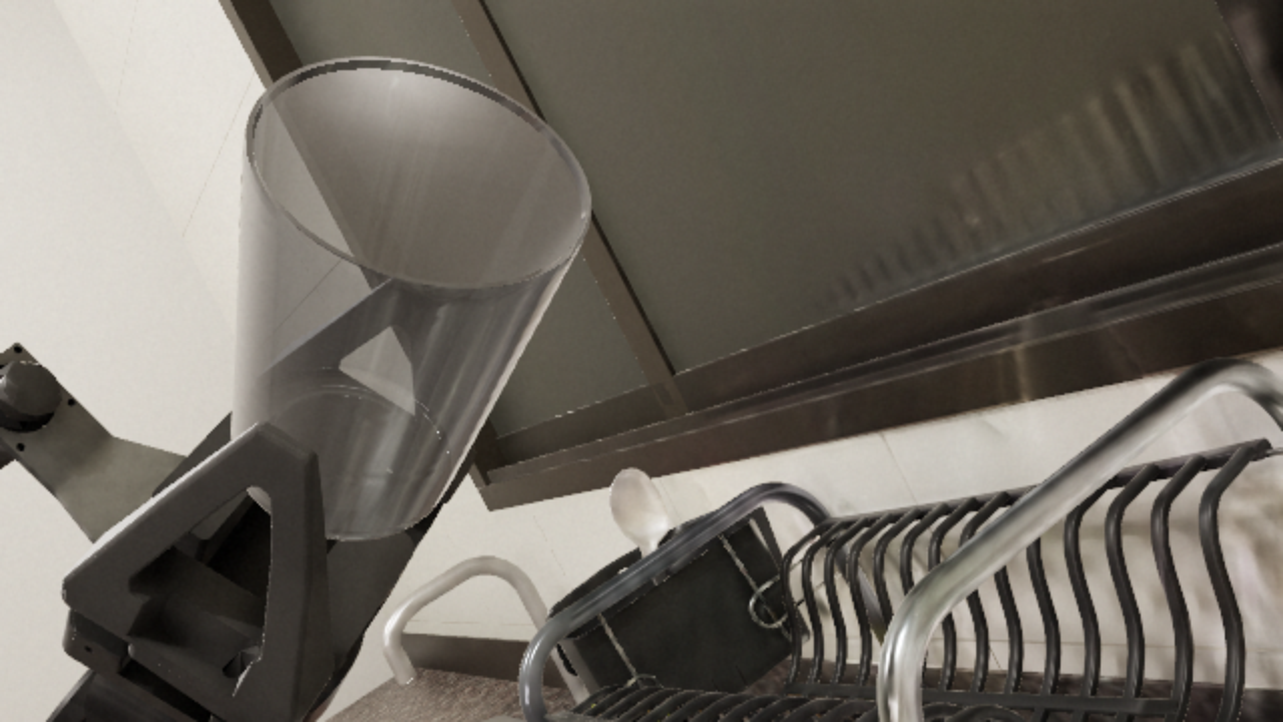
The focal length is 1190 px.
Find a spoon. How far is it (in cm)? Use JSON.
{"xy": [652, 518], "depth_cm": 89.9}
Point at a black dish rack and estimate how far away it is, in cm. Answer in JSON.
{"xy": [742, 580], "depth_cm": 87.8}
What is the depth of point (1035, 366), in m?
0.685
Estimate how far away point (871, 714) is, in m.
0.504
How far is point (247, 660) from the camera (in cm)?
29.3
